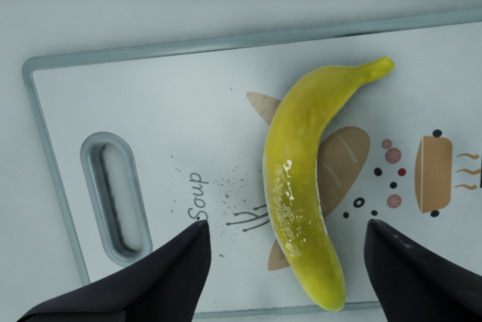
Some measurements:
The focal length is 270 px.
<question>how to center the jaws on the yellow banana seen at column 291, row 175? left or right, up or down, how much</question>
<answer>right by 0.3 inches, up by 0.4 inches</answer>
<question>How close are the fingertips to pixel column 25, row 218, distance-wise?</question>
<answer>9.3 inches</answer>
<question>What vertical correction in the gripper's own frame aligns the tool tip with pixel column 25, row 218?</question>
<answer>down by 1.8 inches</answer>
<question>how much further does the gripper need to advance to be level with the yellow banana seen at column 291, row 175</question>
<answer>1.9 inches</answer>
